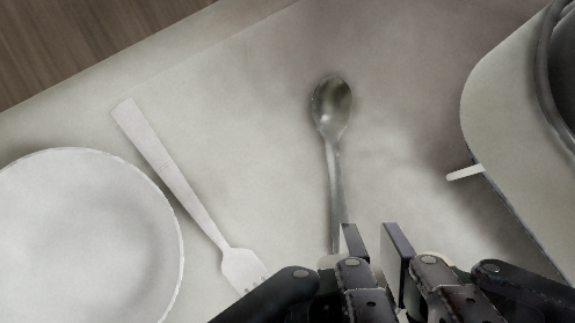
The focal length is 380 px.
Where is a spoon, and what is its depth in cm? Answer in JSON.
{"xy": [335, 97], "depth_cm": 26.7}
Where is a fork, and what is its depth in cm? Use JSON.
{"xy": [139, 131], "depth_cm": 26.1}
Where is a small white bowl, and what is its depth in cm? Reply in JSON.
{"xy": [44, 226], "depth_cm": 25.8}
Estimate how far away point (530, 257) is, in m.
0.28
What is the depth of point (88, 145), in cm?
26.4
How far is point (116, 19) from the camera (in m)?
1.15
